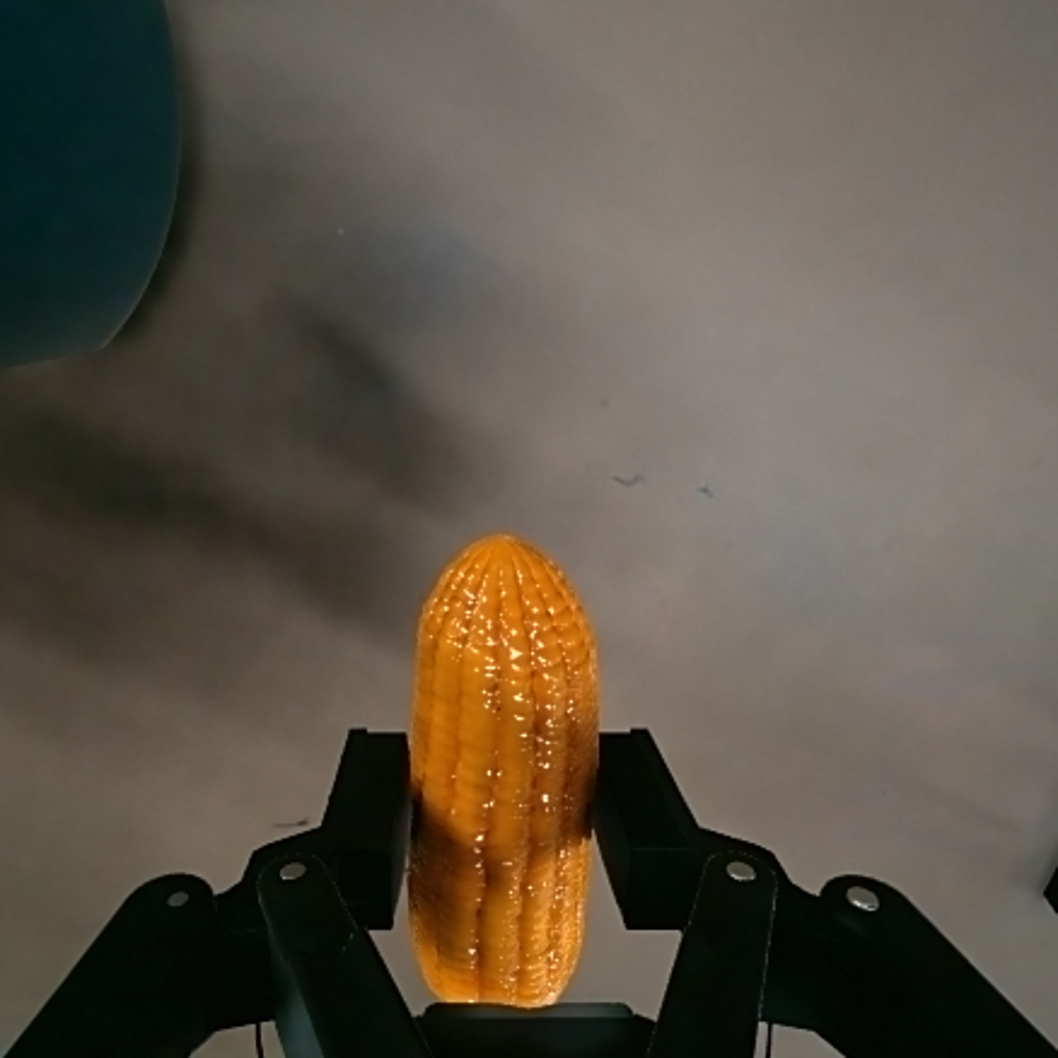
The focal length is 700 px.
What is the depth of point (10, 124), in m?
0.15
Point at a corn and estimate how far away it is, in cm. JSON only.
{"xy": [479, 863], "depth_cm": 15.2}
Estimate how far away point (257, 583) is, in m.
0.34
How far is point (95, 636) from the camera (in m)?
0.35
